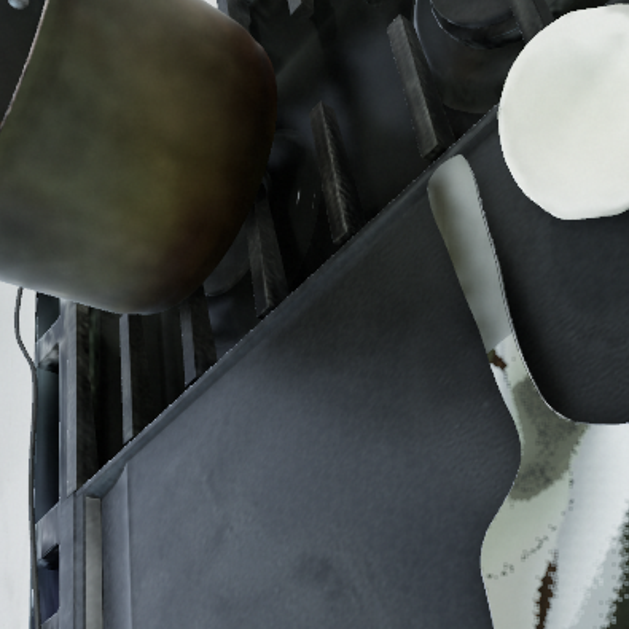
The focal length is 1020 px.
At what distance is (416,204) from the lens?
414mm

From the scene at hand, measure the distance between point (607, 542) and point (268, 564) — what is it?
0.563ft

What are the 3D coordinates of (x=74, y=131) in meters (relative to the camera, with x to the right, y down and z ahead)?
(-0.101, -0.077, 0.445)

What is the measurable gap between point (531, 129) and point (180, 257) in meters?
0.22

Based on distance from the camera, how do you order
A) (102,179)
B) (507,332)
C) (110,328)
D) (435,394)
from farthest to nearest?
(110,328), (102,179), (435,394), (507,332)

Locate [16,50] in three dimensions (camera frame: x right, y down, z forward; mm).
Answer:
(-166, -148, 591)

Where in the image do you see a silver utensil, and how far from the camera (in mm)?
(588,499), 299 mm

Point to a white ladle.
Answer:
(628, 85)

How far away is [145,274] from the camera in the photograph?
1.647ft

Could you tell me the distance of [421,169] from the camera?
0.50m

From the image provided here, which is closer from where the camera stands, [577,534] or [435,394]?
[577,534]

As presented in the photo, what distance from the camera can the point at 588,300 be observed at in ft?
1.07

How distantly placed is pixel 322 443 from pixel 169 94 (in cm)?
17.4

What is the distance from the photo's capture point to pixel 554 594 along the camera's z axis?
0.29 meters

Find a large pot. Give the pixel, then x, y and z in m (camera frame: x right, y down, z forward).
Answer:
[132, 107], at (-0.079, -0.090, 0.457)

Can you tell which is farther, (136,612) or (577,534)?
(136,612)

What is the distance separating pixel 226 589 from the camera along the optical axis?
1.429 feet

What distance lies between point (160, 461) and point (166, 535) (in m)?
0.04

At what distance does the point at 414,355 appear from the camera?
0.39 m

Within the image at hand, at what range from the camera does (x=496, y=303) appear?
34.9 centimetres
